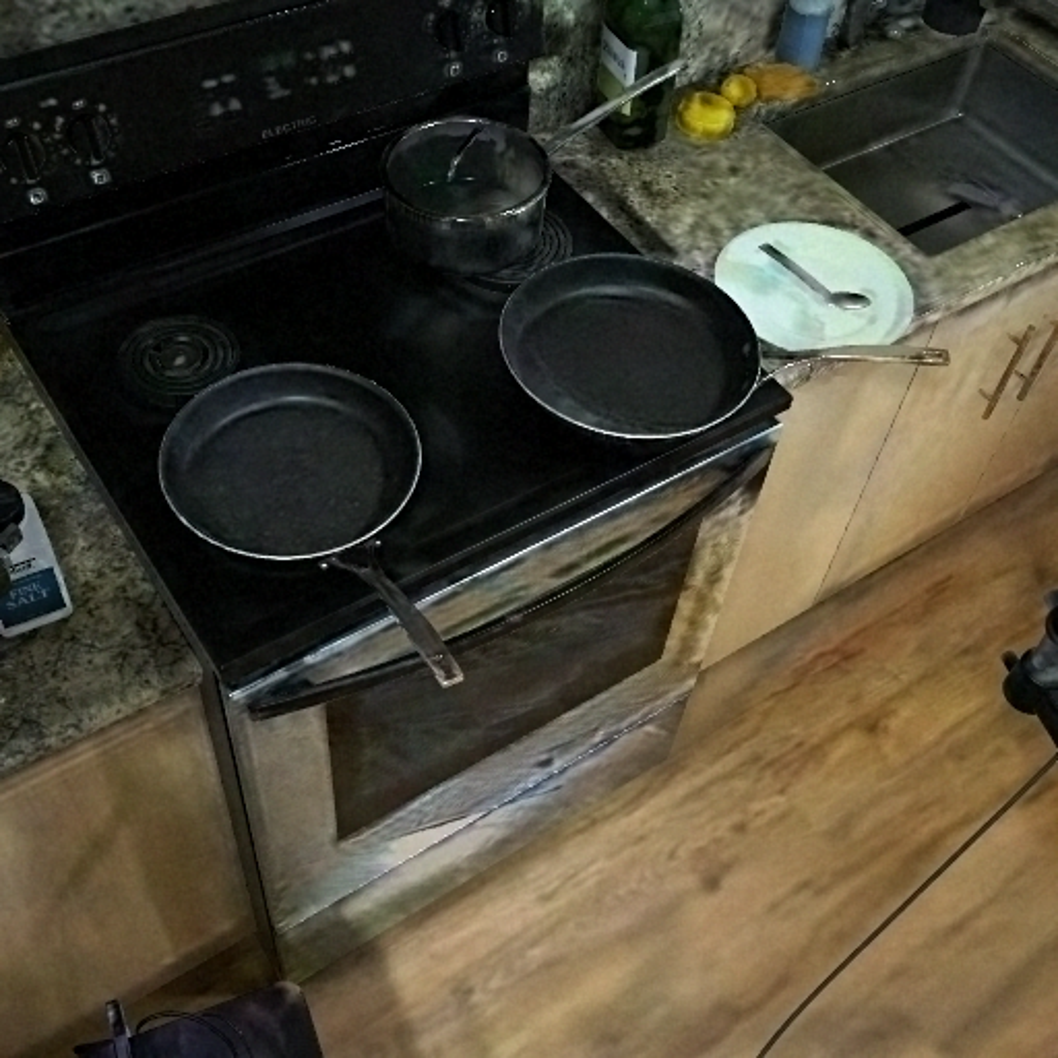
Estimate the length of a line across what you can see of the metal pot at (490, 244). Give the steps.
Physical span ≈ 20.3 cm
Opposite edges: (384, 225), (543, 225)
Span in the image = 543 − 384 = 159 px
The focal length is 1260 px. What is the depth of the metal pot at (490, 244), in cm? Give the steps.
Depth = focal length × physical span ÷ span in the image = 1260 × 20.3 ÷ 159 = 160.9 cm
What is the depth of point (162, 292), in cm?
157.6
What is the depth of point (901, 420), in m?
2.040
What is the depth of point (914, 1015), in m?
2.063
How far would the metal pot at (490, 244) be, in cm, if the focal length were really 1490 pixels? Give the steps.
Depth = focal length × physical span ÷ span in the image = 1490 × 20.3 ÷ 159 = 190.2 cm
